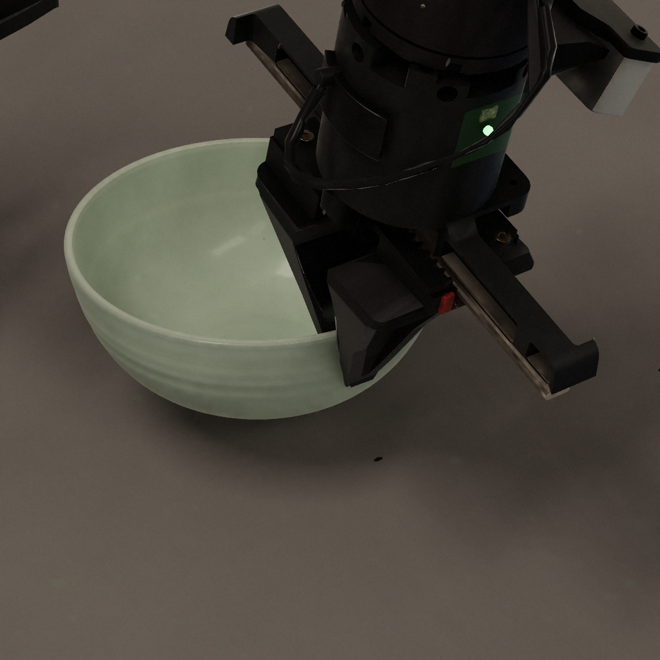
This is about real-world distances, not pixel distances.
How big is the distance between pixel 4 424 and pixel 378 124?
0.243 metres

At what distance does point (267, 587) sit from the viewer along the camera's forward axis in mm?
698

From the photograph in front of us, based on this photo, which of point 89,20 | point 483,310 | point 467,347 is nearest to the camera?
point 483,310

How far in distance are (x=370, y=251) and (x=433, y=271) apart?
0.056 m

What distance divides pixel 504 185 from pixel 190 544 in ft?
0.577

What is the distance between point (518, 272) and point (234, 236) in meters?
0.176

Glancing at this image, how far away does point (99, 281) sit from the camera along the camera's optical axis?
2.462 feet

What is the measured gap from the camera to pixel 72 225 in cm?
73.3

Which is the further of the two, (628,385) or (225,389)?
(628,385)

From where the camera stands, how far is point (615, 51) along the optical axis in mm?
641

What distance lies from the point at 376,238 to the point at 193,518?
140mm

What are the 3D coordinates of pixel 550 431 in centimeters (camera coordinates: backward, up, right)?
(-76.8, -3.7, 8.1)

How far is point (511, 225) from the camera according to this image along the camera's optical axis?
63.7 cm

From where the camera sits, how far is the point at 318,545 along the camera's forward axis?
715 mm

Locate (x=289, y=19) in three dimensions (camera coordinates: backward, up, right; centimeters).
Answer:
(-67.5, 10.0, -1.3)

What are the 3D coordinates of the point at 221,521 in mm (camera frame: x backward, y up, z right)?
(-725, -66, -38)

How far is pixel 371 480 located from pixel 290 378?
0.074 meters

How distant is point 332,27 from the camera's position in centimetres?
102.5

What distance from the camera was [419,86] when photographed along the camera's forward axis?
57.5 cm

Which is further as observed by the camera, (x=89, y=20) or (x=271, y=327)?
(x=89, y=20)

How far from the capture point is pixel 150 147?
0.929 meters

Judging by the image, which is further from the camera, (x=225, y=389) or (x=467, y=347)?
(x=467, y=347)

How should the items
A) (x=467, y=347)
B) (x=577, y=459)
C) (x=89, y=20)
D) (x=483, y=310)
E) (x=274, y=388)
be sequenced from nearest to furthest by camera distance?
(x=483, y=310)
(x=274, y=388)
(x=577, y=459)
(x=467, y=347)
(x=89, y=20)
